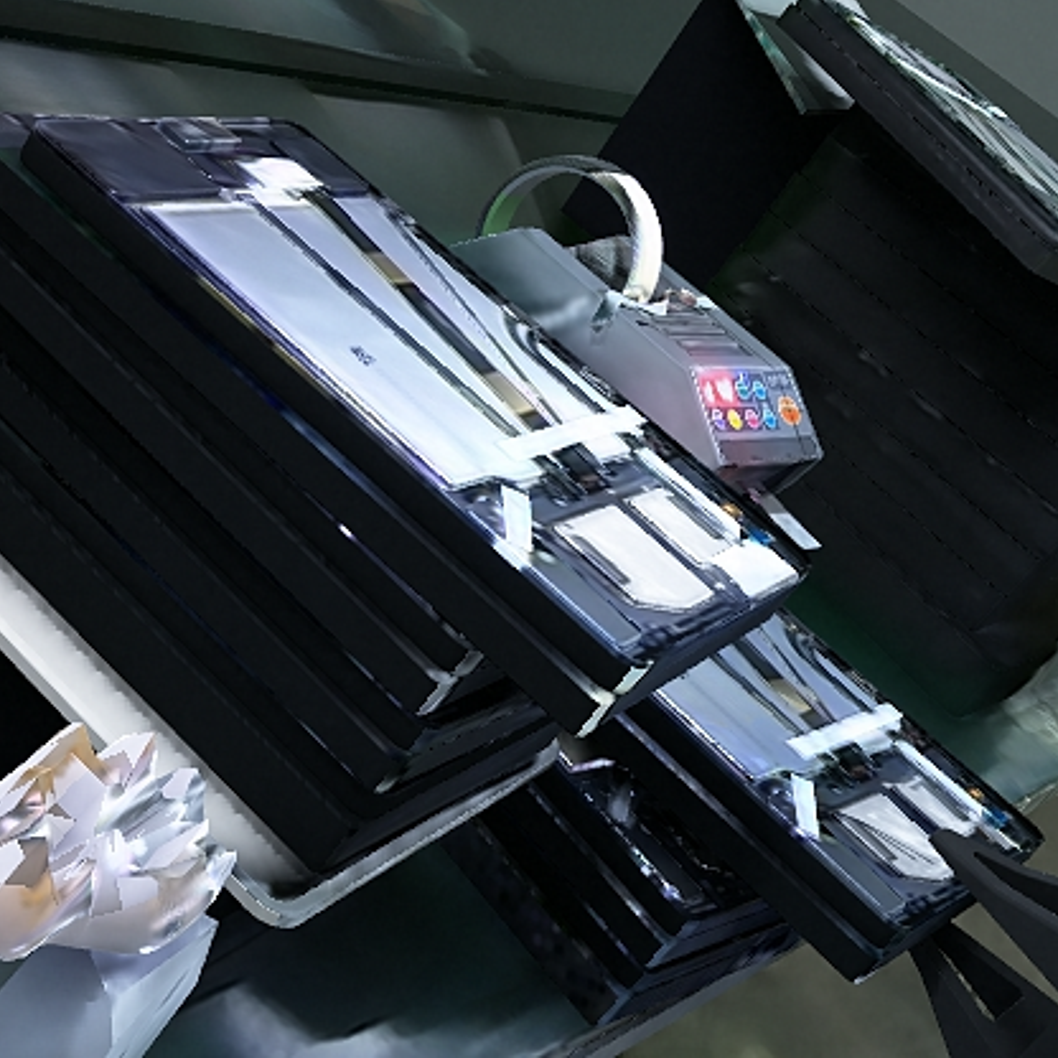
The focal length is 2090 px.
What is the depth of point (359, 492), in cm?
57.4
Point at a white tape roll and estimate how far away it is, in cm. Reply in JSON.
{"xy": [642, 270], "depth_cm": 100.6}
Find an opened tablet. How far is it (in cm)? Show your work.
Pixel: (542, 479)
Edge pixels: (78, 119), (706, 658)
Span in the image = sqrt((706 - 78)^2 + (658 - 119)^2) = 828 px
Physical span: about 24.7 cm
Distance from the camera = focal length * physical span / span in the image = 2090 * 24.7 / 828 = 62.3 cm
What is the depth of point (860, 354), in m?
1.174
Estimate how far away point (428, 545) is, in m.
0.566
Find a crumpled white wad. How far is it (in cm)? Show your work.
Pixel: (64, 845)
Edge pixels: (9, 775), (142, 953)
Span in the image = sqrt((142 - 9)^2 + (953 - 775)^2) = 222 px
Physical span: about 5.5 cm
Distance from the camera = focal length * physical span / span in the image = 2090 * 5.5 / 222 = 51.8 cm
